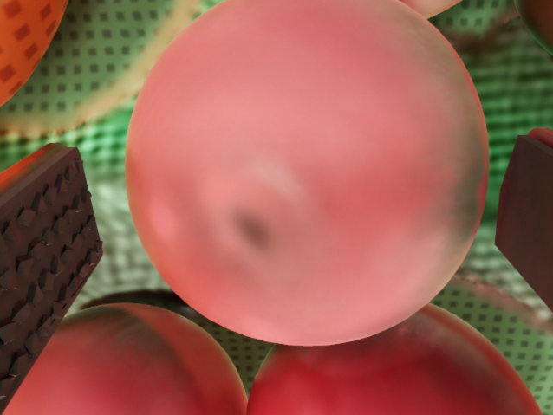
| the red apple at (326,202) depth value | 70 millimeters. |
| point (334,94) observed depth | 70 millimeters. |
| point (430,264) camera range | 79 millimeters. |
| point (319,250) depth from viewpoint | 72 millimeters. |
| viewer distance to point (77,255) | 84 millimeters. |
